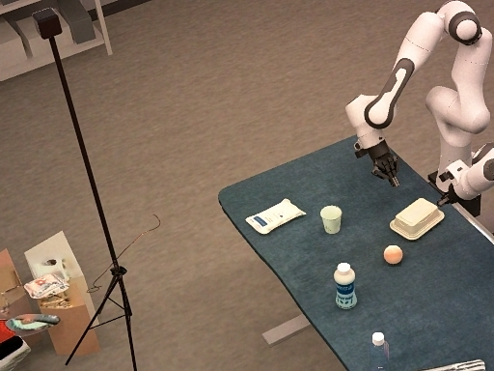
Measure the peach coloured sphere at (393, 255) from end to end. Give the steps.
Physical size ≈ 6.3 cm
Edges: (393, 245), (393, 263)
Apparent size = 263 - 245 = 18 px
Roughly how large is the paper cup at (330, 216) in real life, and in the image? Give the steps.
Physical size ≈ 10.0 cm
Edges: (330, 206), (330, 233)
Apparent size = 233 - 206 = 27 px
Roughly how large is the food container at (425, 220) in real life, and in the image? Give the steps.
Physical size ≈ 16.8 cm
Edges: (398, 233), (434, 205)
Apparent size = √((434 - 398)² + (233 - 205)²) = 46 px
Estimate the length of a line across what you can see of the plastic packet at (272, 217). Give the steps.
Physical size ≈ 18.4 cm
Edges: (253, 227), (296, 206)
Apparent size = √((296 - 253)² + (227 - 206)²) = 48 px
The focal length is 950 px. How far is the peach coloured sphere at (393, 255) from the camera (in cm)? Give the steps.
Depth = focal length × physical size / apparent size = 950 × 6.3 / 18 = 332.5 cm
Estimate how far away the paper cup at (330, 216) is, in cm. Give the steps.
Depth = focal length × physical size / apparent size = 950 × 10.0 / 27 = 351.9 cm
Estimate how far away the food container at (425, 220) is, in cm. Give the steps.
Depth = focal length × physical size / apparent size = 950 × 16.8 / 46 = 347.0 cm
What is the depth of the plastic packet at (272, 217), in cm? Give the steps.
Depth = focal length × physical size / apparent size = 950 × 18.4 / 48 = 364.2 cm
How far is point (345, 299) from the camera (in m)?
3.15
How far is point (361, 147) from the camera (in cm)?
341.5
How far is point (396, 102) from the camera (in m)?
3.33
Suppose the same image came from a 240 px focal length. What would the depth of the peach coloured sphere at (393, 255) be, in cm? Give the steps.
Depth = focal length × physical size / apparent size = 240 × 6.3 / 18 = 84.0 cm
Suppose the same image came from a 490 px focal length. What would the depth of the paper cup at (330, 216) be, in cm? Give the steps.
Depth = focal length × physical size / apparent size = 490 × 10.0 / 27 = 181.5 cm
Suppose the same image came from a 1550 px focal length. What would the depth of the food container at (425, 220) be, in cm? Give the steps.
Depth = focal length × physical size / apparent size = 1550 × 16.8 / 46 = 566.1 cm
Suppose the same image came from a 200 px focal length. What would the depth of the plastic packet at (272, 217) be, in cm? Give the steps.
Depth = focal length × physical size / apparent size = 200 × 18.4 / 48 = 76.7 cm
